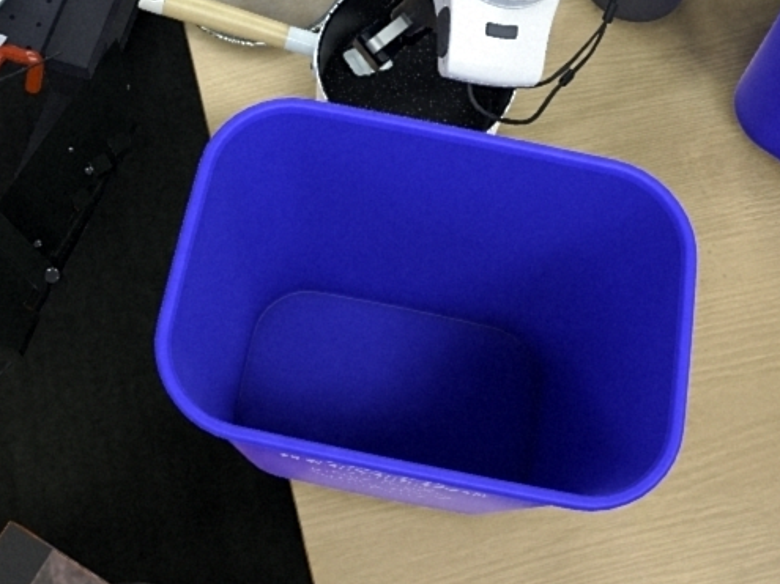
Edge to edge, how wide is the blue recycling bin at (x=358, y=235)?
about 29.1 centimetres
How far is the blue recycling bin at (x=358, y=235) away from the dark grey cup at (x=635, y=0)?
about 36.8 centimetres
